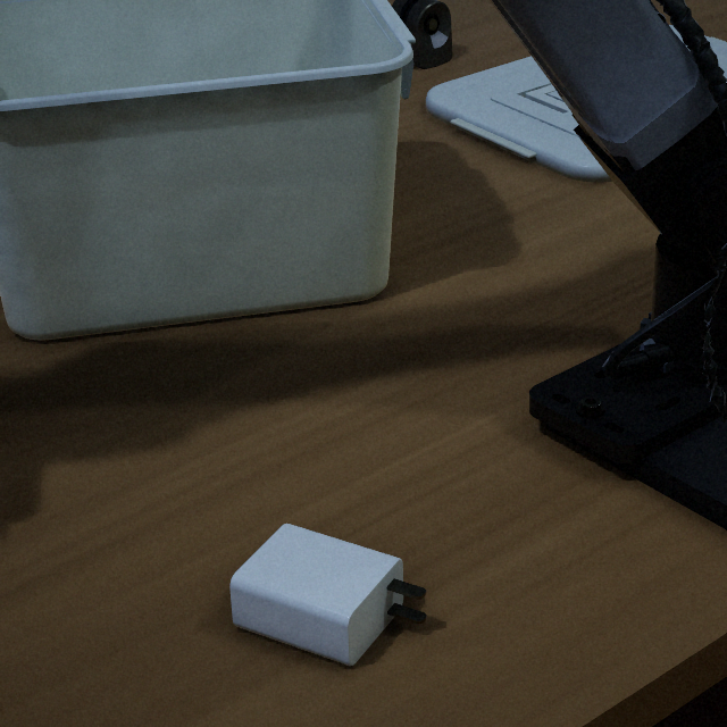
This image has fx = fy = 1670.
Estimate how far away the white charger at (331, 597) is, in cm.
68.9
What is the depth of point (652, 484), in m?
0.774
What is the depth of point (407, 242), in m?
1.006
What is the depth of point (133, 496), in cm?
78.1
